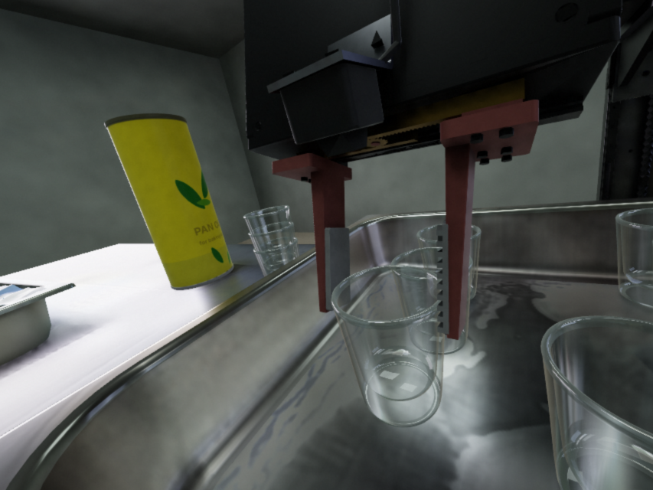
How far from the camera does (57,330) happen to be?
357 mm

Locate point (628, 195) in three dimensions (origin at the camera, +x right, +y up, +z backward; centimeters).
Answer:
(73.7, 12.2, -54.3)

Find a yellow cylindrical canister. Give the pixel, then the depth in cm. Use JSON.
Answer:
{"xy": [175, 224], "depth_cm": 36.9}

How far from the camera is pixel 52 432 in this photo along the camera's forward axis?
98 millimetres

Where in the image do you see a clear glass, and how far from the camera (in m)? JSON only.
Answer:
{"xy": [378, 334], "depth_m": 0.094}

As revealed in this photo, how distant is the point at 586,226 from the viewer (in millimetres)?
198

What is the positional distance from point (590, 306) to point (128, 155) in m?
0.505

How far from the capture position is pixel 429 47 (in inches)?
3.01

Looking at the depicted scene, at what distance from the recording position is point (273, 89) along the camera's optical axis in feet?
0.243

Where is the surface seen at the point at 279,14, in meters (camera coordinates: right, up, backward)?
(-0.021, 0.110, -0.116)

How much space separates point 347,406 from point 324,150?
0.141 metres

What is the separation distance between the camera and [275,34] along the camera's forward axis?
11.8 cm

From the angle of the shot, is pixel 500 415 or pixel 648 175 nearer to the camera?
pixel 500 415

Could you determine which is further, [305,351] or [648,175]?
[648,175]

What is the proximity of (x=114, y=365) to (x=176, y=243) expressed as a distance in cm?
17.0

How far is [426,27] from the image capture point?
76 millimetres

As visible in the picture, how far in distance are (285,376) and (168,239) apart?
0.291 meters

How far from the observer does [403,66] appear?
8.2 centimetres

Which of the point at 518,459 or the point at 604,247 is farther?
the point at 604,247
